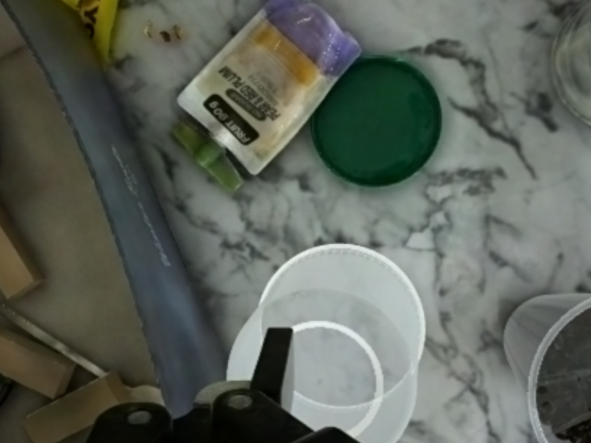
the green lid at (375,116) offset left or right of the fingertips ... left 0.004 meters
gripper-frame in-plane gripper move to the wooden block at (42,369) ... left 0.235 meters, then down 0.110 meters
the small packet at (246,92) left or right of hand ... left
Own-frame vertical TCP shift toward the green lid at (375,116) ... up
